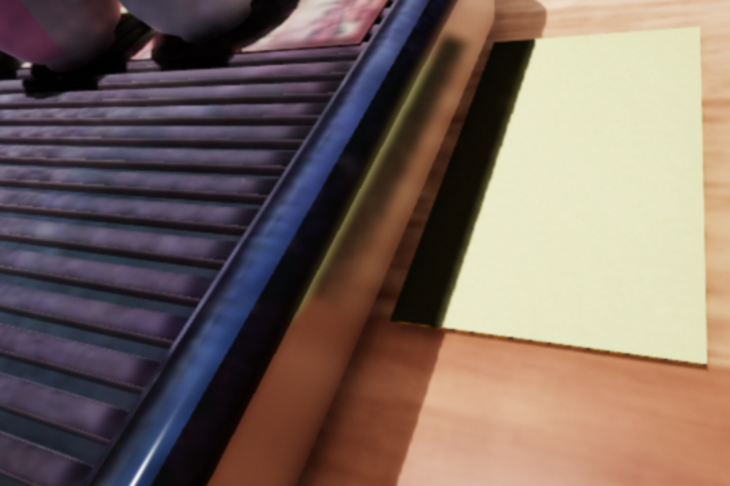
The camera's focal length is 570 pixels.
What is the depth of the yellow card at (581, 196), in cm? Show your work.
Actual size ≈ 7.3 cm
Opposite edges: (436, 196), (702, 196)
Size in the image = 702 − 436 = 266 px
Depth = focal length × actual size ÷ size in the image = 570 × 7.3 ÷ 266 = 15.6 cm
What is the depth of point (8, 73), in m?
0.23
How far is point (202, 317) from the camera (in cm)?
9.3
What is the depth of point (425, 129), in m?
0.17
